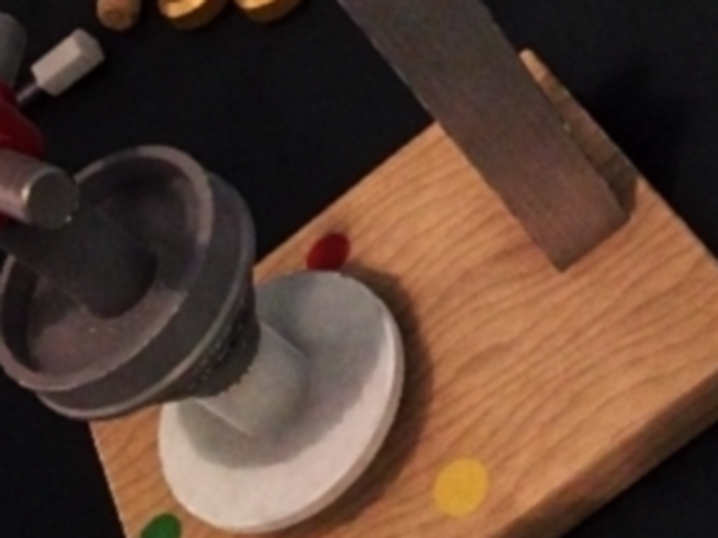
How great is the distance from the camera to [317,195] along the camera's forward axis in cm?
36.9

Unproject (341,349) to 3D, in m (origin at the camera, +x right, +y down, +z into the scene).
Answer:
(-0.004, 0.018, 0.285)

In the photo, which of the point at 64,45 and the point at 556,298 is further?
the point at 64,45

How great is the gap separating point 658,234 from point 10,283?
0.447ft

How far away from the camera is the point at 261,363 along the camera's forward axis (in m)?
0.272

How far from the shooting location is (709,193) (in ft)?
0.976

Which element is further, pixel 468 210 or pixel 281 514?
pixel 468 210

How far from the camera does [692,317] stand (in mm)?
261

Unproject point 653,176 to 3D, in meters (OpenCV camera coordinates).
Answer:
(0.072, -0.023, 0.309)

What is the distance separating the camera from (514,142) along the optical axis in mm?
255

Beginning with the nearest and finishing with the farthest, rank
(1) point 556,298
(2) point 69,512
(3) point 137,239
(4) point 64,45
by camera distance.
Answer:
(3) point 137,239 < (1) point 556,298 < (2) point 69,512 < (4) point 64,45

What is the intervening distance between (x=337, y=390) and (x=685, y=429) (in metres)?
0.075

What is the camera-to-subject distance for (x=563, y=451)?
26.2cm

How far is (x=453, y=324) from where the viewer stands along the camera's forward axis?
29.4cm

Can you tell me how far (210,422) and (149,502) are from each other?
0.035 meters

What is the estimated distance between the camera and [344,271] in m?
0.322

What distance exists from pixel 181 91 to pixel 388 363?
184 millimetres
